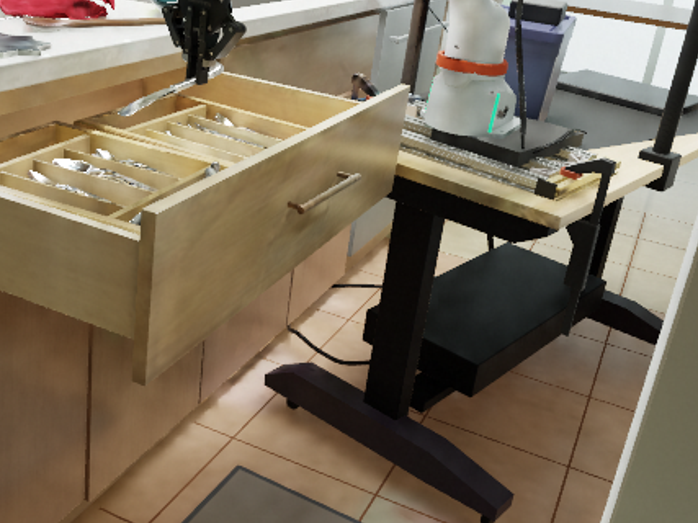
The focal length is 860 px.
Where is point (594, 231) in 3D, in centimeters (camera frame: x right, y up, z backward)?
(43.4, 5.5, -155.5)

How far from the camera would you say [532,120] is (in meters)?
1.82

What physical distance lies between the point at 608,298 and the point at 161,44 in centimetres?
163.8

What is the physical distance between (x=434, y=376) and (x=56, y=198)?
1.15 meters

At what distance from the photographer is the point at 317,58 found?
6.813 feet

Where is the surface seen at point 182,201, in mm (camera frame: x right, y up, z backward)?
(-172, 61, -869)

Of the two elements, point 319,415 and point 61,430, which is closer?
point 61,430

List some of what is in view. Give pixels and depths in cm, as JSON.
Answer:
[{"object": "open wooden drawer", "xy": [183, 277], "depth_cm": 92.0}, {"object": "brown wooden utensil", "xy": [62, 23], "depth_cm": 134.5}]

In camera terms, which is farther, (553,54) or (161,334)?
(553,54)

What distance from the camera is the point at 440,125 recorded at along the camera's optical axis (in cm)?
164.9

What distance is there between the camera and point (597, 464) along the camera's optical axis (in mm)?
2063

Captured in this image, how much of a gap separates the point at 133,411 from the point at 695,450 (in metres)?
1.29

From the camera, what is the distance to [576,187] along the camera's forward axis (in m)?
1.57

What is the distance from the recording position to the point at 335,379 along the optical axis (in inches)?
77.44

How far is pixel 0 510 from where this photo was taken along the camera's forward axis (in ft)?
4.50

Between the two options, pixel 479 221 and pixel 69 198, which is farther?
pixel 479 221

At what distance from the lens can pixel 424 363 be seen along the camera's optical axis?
2.05m

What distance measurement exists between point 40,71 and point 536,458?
4.723 ft
